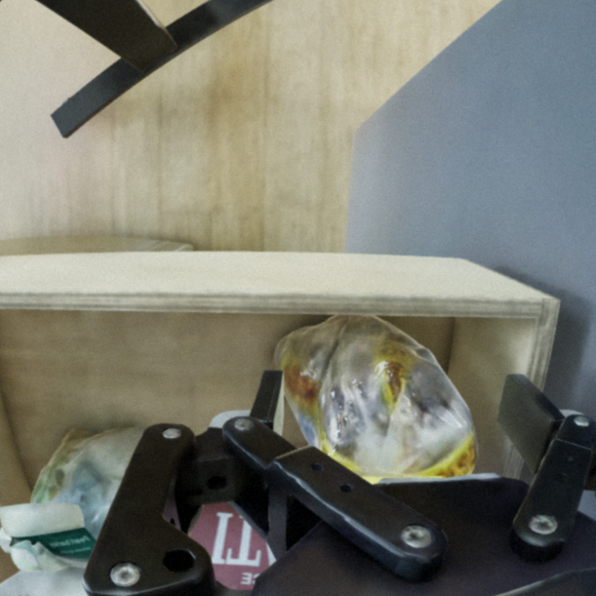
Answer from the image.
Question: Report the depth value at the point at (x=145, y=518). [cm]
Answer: 7.2 cm.

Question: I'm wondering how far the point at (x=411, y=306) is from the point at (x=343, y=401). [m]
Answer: 0.051 m.

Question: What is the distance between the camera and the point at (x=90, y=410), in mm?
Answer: 256 mm.

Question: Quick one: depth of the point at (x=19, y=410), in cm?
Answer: 25.7 cm.

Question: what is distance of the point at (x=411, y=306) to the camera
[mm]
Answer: 149 mm.

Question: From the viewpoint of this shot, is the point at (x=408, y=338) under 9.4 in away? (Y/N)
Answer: Y.

